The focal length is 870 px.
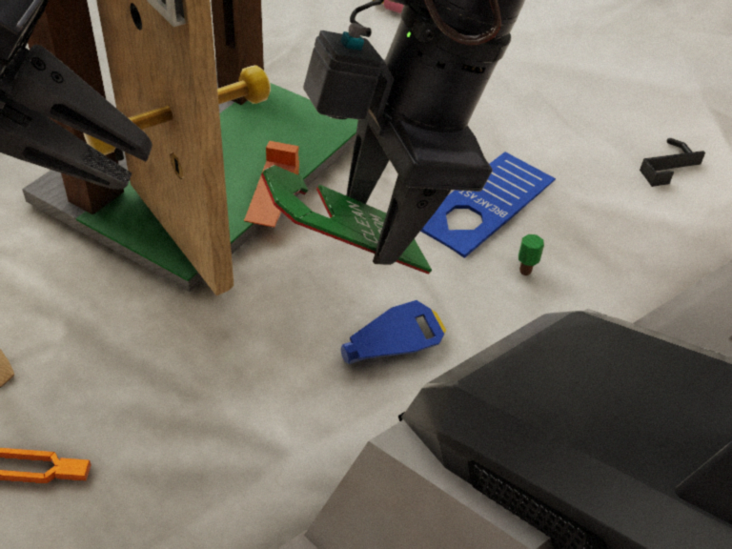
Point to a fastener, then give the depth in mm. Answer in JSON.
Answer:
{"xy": [61, 467], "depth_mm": 548}

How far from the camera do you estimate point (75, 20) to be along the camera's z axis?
1.964ft

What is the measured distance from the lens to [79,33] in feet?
1.991

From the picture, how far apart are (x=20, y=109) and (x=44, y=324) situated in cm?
24.7

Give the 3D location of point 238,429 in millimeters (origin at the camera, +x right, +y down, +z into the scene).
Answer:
(-86, 104, 583)

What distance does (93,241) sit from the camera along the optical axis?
0.708 metres

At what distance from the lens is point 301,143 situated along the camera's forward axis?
30.79 inches

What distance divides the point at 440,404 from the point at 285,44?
2.078 ft

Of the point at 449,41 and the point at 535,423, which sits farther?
the point at 449,41

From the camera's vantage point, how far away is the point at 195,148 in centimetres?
54.7

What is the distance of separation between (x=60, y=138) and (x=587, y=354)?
28.0cm

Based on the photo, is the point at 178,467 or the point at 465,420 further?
the point at 178,467

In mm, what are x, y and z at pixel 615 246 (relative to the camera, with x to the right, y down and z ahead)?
(210, -24, 730)

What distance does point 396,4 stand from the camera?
0.969 m

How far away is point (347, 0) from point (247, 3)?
0.265 m

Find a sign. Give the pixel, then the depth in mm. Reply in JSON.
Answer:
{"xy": [367, 219], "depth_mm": 542}

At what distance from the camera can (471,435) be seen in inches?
13.51

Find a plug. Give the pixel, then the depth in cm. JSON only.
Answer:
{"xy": [535, 252], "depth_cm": 67.3}

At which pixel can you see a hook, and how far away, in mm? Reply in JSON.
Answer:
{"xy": [656, 177], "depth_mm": 776}

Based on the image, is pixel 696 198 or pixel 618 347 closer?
pixel 618 347

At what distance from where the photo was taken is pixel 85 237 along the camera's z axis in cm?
71.1
